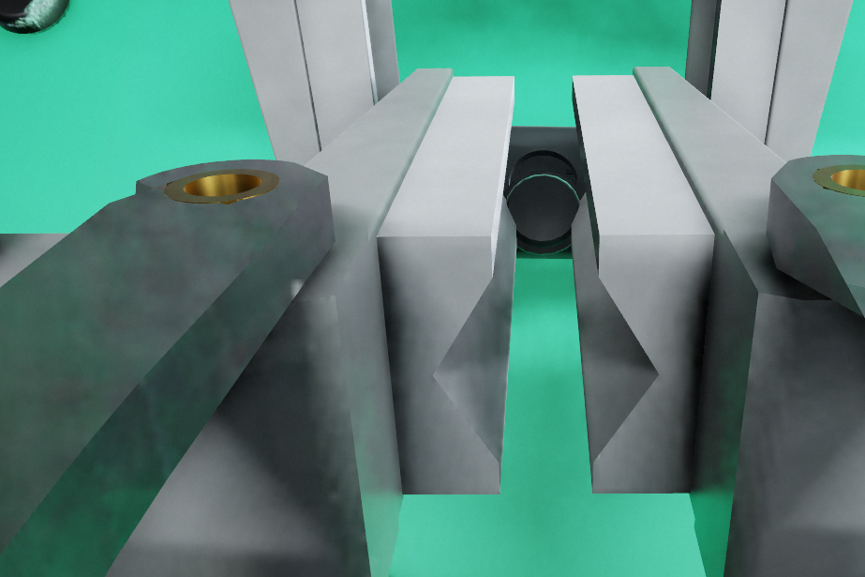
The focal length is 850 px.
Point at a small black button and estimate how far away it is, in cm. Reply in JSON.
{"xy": [559, 198], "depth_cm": 11.0}
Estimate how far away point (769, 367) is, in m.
0.05
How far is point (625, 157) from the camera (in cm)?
7.2
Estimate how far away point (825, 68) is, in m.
0.10
